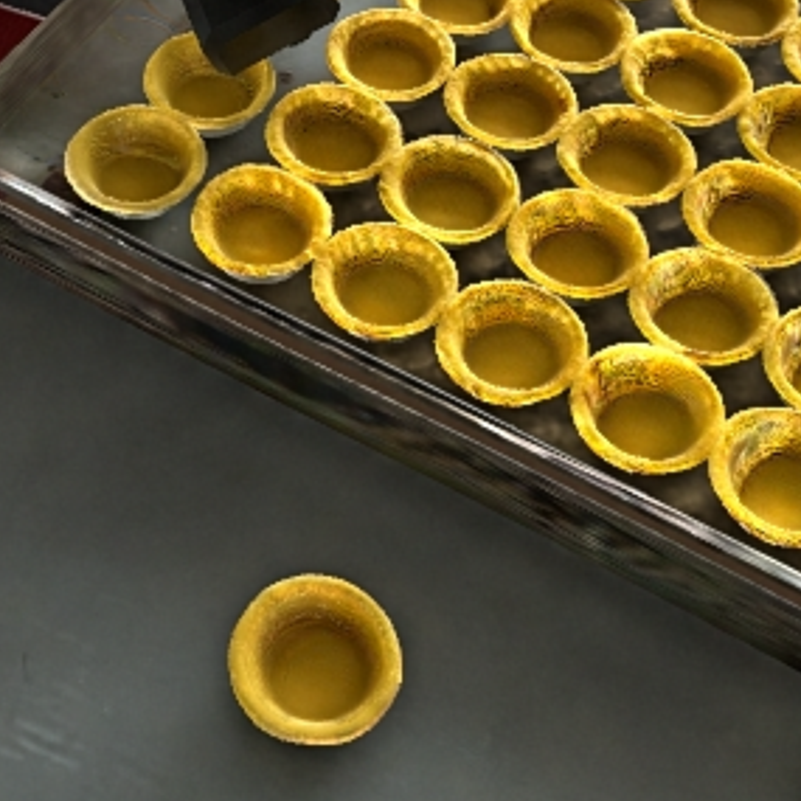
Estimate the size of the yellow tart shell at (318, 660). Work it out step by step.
Real span ~ 6.6 cm
Opposite edges: (227, 660), (401, 660)
Span in the image = 401 - 227 = 174 px
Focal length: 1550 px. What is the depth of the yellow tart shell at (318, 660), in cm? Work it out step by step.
Depth = focal length * real span / span in the image = 1550 * 6.6 / 174 = 58.8 cm
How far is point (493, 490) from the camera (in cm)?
64.4
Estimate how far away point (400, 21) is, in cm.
78.8
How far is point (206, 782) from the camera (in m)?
0.58
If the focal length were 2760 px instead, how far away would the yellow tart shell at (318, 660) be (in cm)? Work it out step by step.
Depth = focal length * real span / span in the image = 2760 * 6.6 / 174 = 104.7 cm
